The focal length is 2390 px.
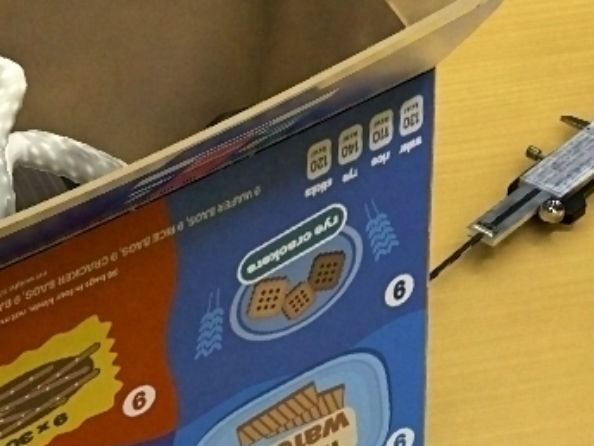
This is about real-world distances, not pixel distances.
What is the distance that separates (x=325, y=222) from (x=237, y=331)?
0.168 ft

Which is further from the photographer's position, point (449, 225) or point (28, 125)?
point (449, 225)

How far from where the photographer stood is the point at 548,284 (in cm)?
114.1

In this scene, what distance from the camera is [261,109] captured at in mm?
725

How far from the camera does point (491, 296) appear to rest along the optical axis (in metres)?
1.132

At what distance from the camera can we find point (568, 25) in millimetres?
1315

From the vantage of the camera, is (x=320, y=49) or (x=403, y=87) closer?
(x=403, y=87)

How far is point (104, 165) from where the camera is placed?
92.9 cm

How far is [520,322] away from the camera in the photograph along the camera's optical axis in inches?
44.02

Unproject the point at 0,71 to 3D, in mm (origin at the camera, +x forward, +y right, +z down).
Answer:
(910, -113, -58)

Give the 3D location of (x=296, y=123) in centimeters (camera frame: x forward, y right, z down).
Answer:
(80.0, 0.0, -3.3)

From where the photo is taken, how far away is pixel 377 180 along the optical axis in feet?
2.870

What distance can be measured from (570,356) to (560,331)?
18mm

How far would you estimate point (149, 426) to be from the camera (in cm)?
87.5

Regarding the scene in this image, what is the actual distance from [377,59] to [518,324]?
14.84 inches

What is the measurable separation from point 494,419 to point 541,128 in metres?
0.223

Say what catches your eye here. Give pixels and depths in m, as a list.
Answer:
- silver caliper [553, 201]: 1.165 m
- white rope [4, 147]: 0.889 m

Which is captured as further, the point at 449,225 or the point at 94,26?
the point at 449,225
